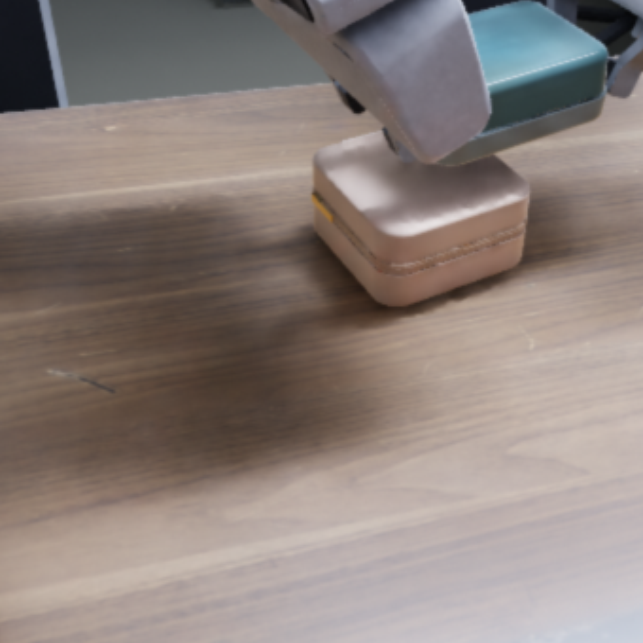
> Between the rounded square box seen at (471,207) and the surface at (0,6), how much farther out is the latter?
(A) 1.597 meters (B) 0.755 meters (C) 0.356 meters
C
> Between the surface at (526,553) and the surface at (483,364), how much farther out is the latter?
(A) 0.181 meters (B) 0.087 meters (C) 0.375 meters (D) 0.778 meters
B
> Between the surface at (422,55) and the surface at (171,360), how much farther out is the latter?
(A) 0.124 meters (B) 0.071 meters (C) 0.041 meters (D) 0.216 meters
A
